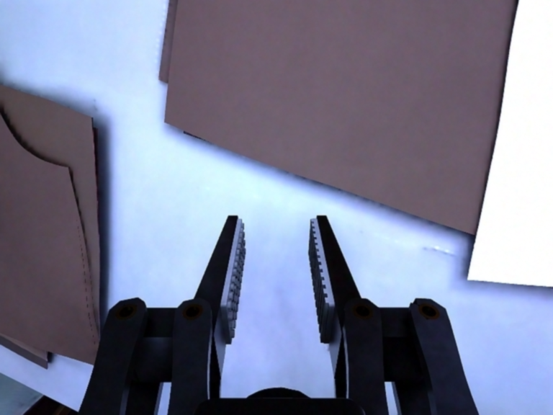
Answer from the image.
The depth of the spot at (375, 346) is 8.3 cm.
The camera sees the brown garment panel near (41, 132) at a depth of 29.7 cm.
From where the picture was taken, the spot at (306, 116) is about 23.2 cm away.
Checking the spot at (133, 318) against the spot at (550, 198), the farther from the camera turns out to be the spot at (550, 198).
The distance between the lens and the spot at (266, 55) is 22.5 cm.
